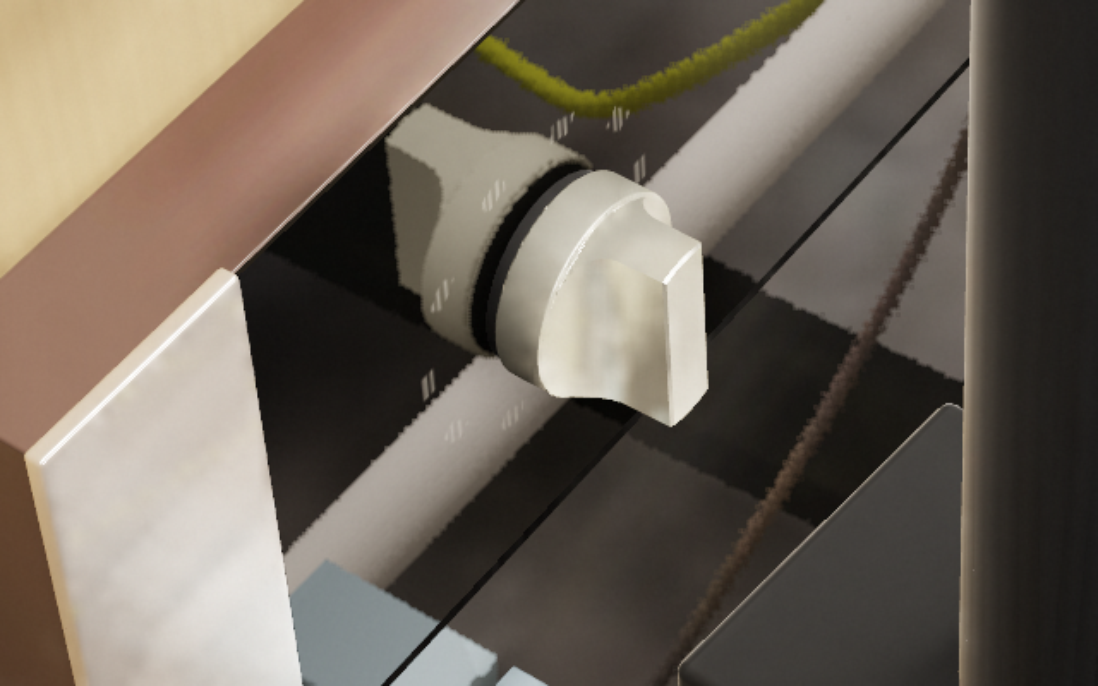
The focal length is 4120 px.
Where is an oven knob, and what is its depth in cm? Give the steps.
Position in the image: (596, 261)
Opposite edges: (583, 397), (639, 185)
Size in pixels = √((639 - 583)² + (397 - 185)²) = 219 px
Real size ≈ 3.8 cm
Distance = focal length · real size / size in pixels = 4120 · 3.8 / 219 = 71.5 cm
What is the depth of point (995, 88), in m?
0.446
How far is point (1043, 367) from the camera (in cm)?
47.2
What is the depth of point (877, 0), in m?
0.750
